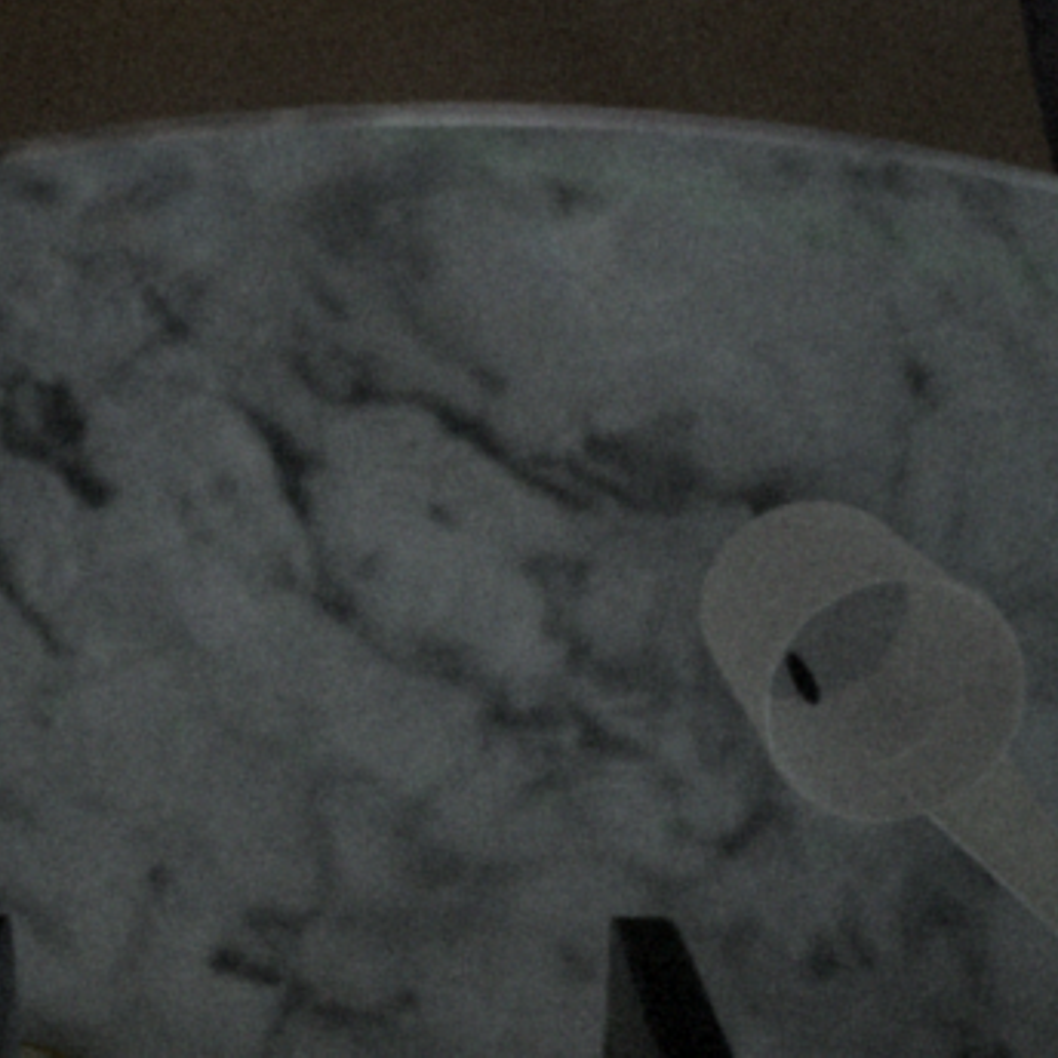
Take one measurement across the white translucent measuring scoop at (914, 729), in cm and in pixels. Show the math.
Real size ≈ 4.5 cm
Endpoints: (850, 817), (999, 615)
Size in pixels = √((999 - 850)² + (817 - 615)²) = 251 px
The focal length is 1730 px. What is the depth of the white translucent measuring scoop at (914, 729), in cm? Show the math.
Depth = focal length · real size / size in pixels = 1730 · 4.5 / 251 = 31.0 cm
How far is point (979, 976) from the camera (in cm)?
37.9
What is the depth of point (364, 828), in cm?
36.4
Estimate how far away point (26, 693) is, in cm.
35.2
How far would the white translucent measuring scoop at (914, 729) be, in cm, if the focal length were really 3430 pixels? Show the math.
Depth = focal length · real size / size in pixels = 3430 · 4.5 / 251 = 61.5 cm
